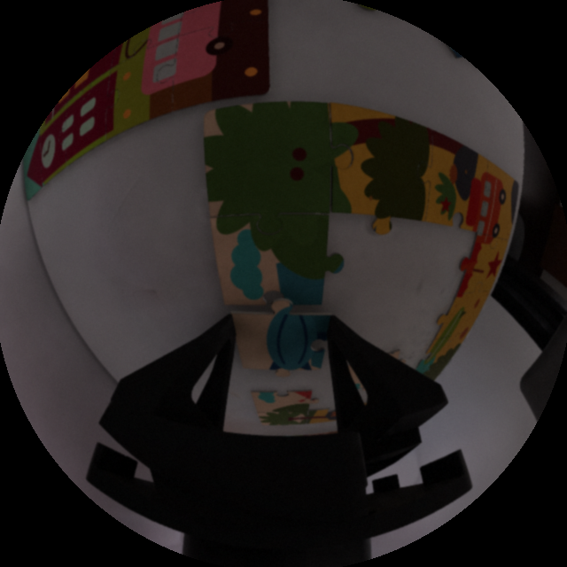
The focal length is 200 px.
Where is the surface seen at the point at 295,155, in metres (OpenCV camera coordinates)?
(0.005, -0.055, 0.074)

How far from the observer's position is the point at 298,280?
106 mm

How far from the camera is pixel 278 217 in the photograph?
8.9 centimetres

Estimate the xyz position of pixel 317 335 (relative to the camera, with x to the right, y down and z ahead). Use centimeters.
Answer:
(2.1, 3.2, 11.8)

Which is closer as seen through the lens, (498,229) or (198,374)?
(198,374)

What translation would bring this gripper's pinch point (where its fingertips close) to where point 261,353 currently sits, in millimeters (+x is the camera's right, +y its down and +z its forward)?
(-13, 23, 11)

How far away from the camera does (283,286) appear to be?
0.108 m

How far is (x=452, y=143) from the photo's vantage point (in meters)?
0.062

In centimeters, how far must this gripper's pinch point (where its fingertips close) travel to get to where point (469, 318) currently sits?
18.3

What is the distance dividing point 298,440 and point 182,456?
27 mm

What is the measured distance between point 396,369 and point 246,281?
8.3cm

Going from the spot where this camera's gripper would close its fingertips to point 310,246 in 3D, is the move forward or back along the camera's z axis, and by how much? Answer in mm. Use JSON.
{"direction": "back", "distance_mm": 19}

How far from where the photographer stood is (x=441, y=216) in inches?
3.38

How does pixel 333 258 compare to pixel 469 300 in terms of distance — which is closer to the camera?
pixel 333 258

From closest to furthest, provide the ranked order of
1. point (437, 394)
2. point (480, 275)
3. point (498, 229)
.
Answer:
point (437, 394) → point (498, 229) → point (480, 275)

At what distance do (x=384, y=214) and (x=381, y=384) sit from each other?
0.078 metres

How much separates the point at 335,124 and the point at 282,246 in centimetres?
6.4

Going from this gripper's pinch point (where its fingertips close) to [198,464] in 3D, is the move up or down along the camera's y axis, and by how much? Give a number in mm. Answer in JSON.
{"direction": "down", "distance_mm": 17}

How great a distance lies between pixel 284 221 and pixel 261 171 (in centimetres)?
2.6

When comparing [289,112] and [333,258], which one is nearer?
[289,112]

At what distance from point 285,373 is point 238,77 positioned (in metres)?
0.182

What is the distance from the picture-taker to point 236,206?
0.085 metres

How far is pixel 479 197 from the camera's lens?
0.076 m

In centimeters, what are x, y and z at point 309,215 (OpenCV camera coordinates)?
(1.2, -3.1, 8.9)

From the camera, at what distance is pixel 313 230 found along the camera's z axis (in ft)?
0.303

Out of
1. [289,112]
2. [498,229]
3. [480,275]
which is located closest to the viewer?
[289,112]

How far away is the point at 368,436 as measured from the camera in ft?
0.165
